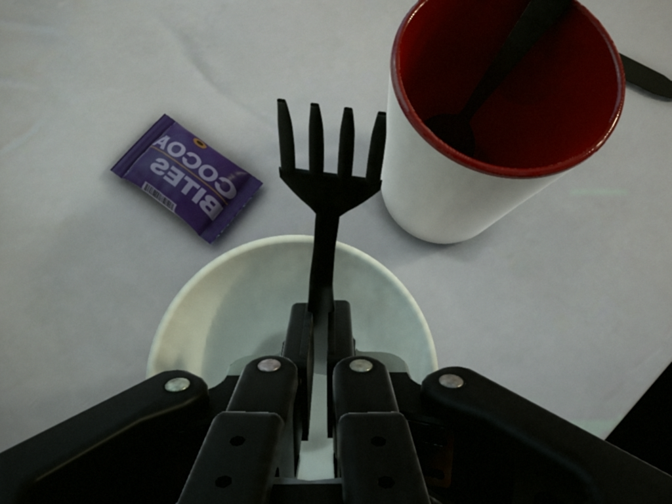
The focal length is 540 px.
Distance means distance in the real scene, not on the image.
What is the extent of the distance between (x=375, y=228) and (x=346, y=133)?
189 mm

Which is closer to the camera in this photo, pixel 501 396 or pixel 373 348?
pixel 501 396

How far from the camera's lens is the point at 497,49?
0.781ft

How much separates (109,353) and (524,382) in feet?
0.682

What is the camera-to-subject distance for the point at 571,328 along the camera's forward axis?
0.279 metres

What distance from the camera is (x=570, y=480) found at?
0.282ft

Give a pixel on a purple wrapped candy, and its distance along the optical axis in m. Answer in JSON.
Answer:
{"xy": [204, 191], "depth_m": 0.275}

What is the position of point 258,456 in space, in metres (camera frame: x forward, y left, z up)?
(0.082, 0.012, -0.031)

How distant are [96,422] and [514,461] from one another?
0.248 ft

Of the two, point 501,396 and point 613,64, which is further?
point 613,64

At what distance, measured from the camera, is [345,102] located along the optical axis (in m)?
0.312

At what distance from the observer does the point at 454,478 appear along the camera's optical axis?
109mm

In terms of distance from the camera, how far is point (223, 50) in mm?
318

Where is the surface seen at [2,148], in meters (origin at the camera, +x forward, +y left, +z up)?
(0.293, 0.183, 0.057)

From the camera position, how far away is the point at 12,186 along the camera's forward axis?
287mm

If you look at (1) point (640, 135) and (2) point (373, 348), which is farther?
(1) point (640, 135)

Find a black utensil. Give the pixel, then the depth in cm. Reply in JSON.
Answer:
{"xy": [332, 201], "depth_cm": 12.0}

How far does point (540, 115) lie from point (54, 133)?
256 millimetres

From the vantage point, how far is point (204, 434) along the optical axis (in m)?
0.107
